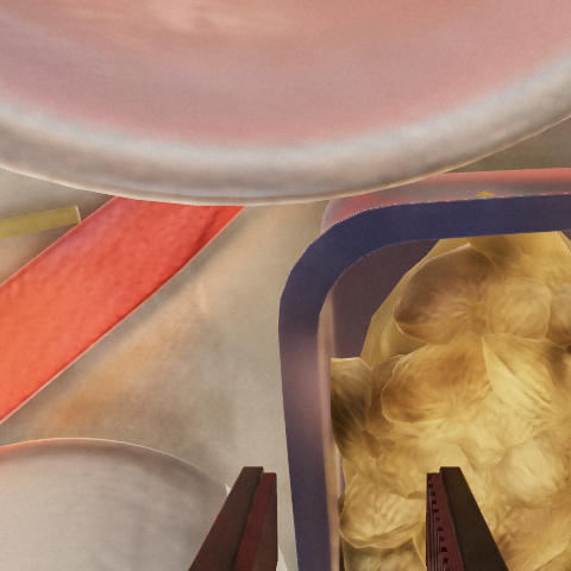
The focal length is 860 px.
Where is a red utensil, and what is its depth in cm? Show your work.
Pixel: (24, 357)
Endpoints: (29, 261), (95, 345)
Apparent size = √((95 - 29)² + (345 - 261)²) = 107 px
Actual size ≈ 3.2 cm
Depth = focal length · actual size / apparent size = 860 · 3.2 / 107 = 25.7 cm
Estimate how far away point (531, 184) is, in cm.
22.7
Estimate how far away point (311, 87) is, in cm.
13.5
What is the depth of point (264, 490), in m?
0.181
